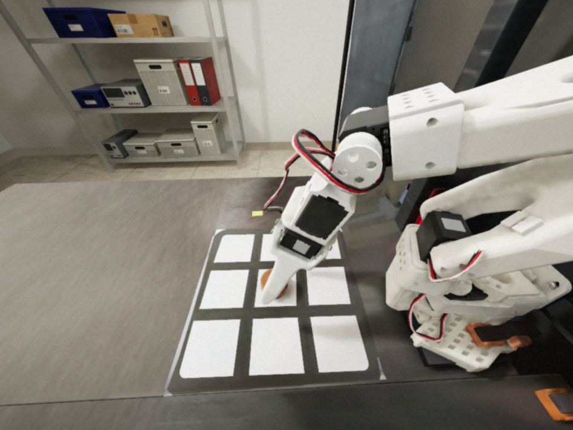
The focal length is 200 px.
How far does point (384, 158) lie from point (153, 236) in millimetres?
344

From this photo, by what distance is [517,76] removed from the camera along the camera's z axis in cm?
9.8

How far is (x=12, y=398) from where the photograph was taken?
18.6 centimetres

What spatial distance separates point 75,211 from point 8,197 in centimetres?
17.0

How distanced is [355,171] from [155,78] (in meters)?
2.069

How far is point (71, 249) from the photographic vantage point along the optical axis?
0.312m

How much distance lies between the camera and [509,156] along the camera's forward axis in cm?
8.4

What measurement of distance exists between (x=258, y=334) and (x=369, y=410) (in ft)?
0.380

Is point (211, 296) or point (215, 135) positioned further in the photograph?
point (215, 135)

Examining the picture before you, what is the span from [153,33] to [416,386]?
2080 mm

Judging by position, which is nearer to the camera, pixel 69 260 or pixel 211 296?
pixel 211 296

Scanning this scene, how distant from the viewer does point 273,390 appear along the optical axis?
179 millimetres

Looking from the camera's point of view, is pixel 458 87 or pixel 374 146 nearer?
pixel 374 146

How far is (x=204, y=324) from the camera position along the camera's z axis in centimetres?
22.4

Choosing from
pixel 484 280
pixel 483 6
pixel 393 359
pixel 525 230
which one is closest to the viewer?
pixel 525 230

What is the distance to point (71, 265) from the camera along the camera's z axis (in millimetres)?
291

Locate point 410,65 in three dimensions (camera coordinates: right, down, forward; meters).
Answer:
(0.189, -0.224, 0.299)

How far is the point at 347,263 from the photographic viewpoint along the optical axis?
0.897 ft

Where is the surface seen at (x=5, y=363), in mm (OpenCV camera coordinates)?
(-269, 143, 207)

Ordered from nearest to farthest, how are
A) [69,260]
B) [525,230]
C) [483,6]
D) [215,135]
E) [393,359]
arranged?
[525,230]
[393,359]
[483,6]
[69,260]
[215,135]

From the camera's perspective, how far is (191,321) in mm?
227

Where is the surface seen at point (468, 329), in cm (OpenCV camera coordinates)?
(17.7, 11.1, 18.7)

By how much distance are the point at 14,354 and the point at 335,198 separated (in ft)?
1.129
